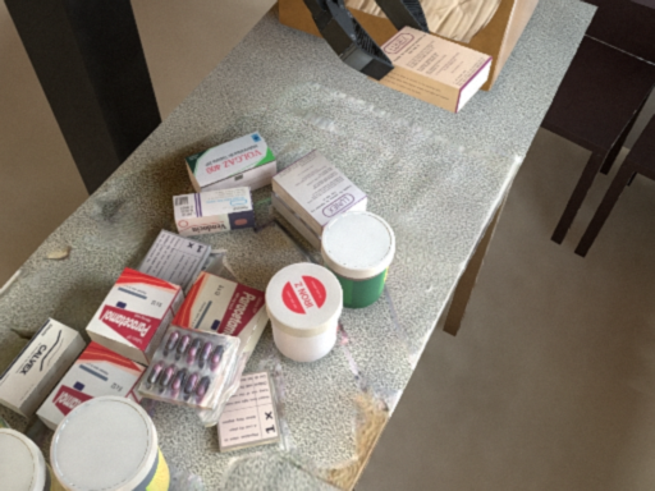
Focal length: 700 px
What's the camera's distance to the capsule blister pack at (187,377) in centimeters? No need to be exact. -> ~74 centimetres.
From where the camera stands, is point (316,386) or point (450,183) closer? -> Point (316,386).
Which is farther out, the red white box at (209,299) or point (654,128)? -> Point (654,128).
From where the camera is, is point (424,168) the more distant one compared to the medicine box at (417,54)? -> Yep.
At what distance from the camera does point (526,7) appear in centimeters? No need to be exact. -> ~104 centimetres.
